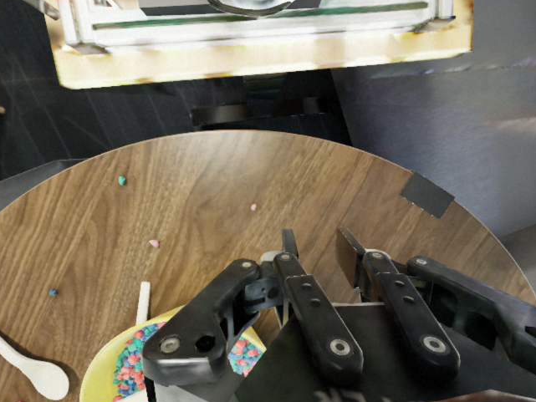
[request] Forward distance along the approach axis, fingertips to the white spoon at (51, 387) (m)?
[reply] 0.072 m
[request] Is the spot at pixel (37, 318) or the spot at pixel (234, 206) nearer my end effector?
[reply] the spot at pixel (234, 206)
[request] Where does the white spoon at (51, 387) sit, left or right, with respect to the gripper?
[reply] left
